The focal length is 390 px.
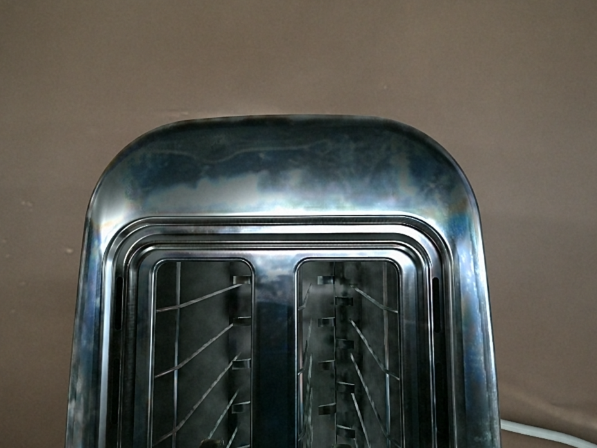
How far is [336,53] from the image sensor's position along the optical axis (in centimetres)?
33.2

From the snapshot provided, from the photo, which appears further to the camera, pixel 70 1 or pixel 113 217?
pixel 70 1

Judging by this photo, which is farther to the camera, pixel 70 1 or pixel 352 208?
pixel 70 1

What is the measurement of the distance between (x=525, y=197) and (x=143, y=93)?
0.335 meters

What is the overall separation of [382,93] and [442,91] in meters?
0.050

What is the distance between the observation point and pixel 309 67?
0.332m

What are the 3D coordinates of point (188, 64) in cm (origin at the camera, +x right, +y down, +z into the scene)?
(-9.7, -14.1, 33.7)

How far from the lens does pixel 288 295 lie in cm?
13.7

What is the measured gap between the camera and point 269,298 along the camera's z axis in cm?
13.7

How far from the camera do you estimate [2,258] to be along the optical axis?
1.079 ft

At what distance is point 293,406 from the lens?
5.27 inches

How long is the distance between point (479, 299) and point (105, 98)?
0.338 m

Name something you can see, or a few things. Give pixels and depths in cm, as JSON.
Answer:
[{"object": "white cord", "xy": [526, 427], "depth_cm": 29.6}]

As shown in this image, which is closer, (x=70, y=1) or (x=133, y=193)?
(x=133, y=193)

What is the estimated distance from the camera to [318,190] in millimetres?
138

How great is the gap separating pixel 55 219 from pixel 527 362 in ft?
1.334

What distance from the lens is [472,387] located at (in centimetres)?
13.2

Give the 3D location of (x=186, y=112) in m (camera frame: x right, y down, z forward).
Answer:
(-0.098, -0.097, 0.333)
